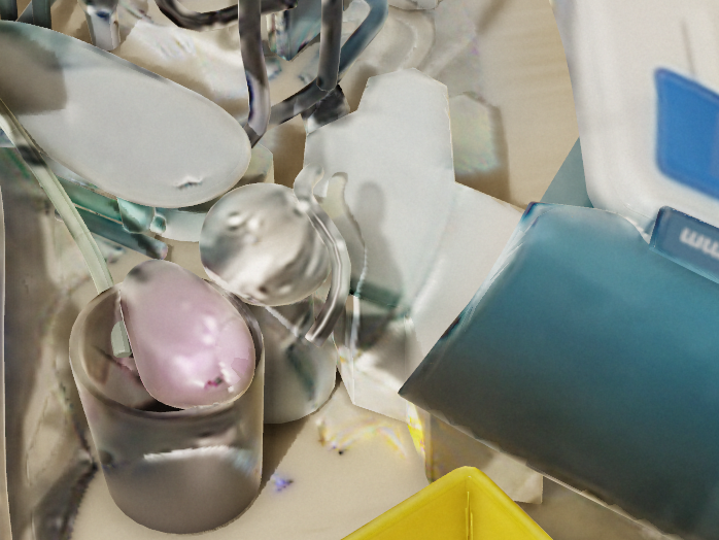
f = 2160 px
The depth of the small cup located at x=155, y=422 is 0.337 m.
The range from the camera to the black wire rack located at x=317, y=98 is 0.398 m.
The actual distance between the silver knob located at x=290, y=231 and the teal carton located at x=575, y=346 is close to 0.058 m.
